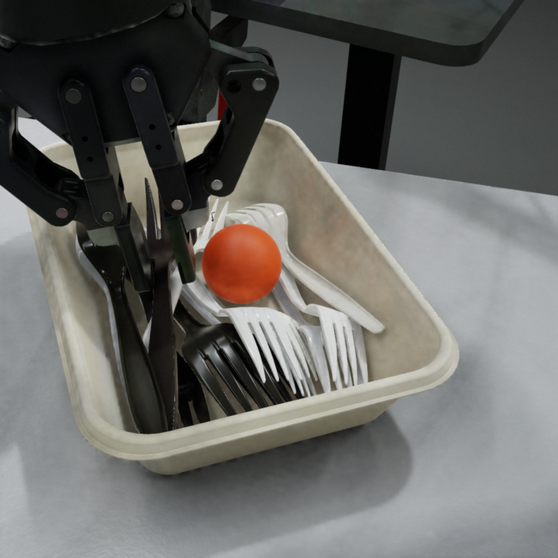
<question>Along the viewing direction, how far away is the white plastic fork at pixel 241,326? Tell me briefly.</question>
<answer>The camera sees the white plastic fork at pixel 241,326 at a depth of 343 mm.</answer>
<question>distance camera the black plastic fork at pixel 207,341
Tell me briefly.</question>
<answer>The z-distance from the camera to the black plastic fork at pixel 207,341 is 346 mm.</answer>
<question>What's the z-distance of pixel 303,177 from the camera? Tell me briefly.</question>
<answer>Pixel 303,177 sits 434 mm from the camera.</answer>
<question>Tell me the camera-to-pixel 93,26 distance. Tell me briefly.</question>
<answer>The estimated depth of pixel 93,26 from the camera is 272 mm.</answer>
